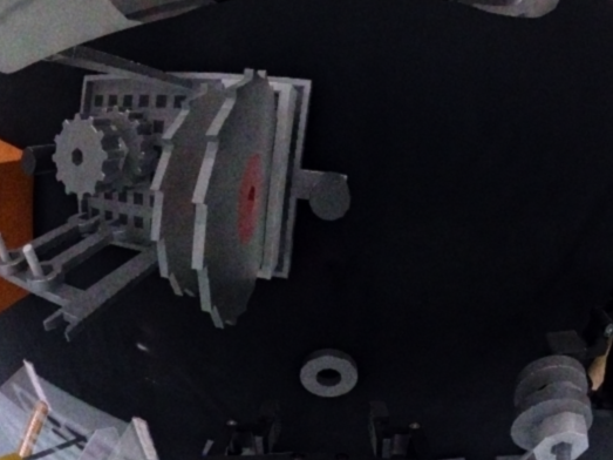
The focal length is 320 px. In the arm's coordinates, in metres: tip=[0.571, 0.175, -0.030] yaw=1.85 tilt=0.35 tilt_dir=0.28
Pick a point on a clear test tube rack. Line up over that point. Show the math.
Clear test tube rack: pixel (130, 459)
Going straight down, the gripper lands at: (326, 362)
Offset right in the picture ≈ -0.178 m
Offset up in the picture ≈ -0.122 m
Picture right, in the arm's axes = (cos(yaw), sin(yaw)) = (cos(1.85), sin(1.85)) = (-0.276, 0.961)
Picture up, in the arm's axes = (-sin(yaw), cos(yaw)) = (-0.961, -0.276)
Move = offset right · picture right + offset up · picture up = -0.178 · (-0.276, 0.961) + (-0.122) · (-0.961, -0.276) = (0.166, -0.137) m
New position = tip + move = (0.571, 0.175) + (0.166, -0.137) = (0.737, 0.038) m
Distance to move = √(0.166² + (-0.137)²) = 0.215 m
Lined up to begin with (within 0.02 m)? 0.215 ≥ 0.02, so no
